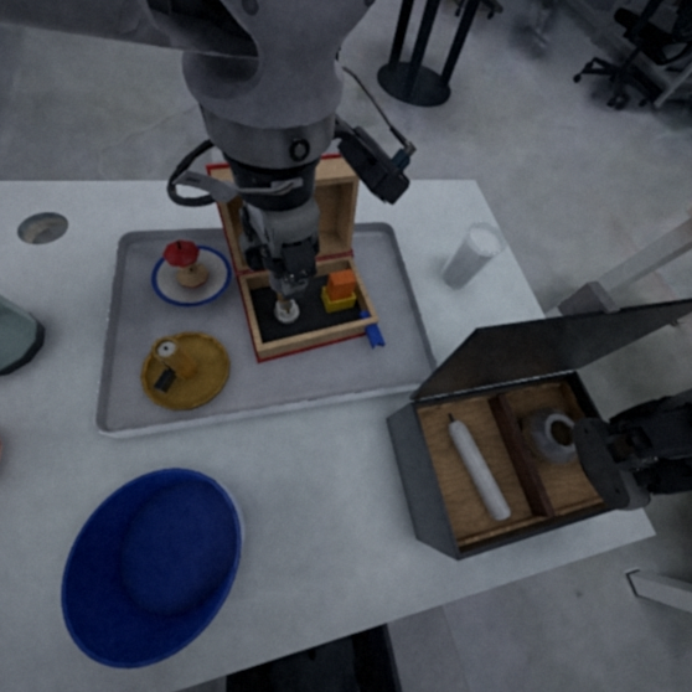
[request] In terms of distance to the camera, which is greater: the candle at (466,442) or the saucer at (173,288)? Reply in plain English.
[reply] Comparing how far the candle at (466,442) and the saucer at (173,288) are from the camera, the farther is the saucer.
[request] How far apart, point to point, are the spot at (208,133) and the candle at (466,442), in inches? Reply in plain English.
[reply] The distance from the spot at (208,133) to the candle at (466,442) is 12.2 inches.
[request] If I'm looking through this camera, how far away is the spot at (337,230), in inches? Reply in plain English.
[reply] The camera is separated from the spot at (337,230) by 16.9 inches.
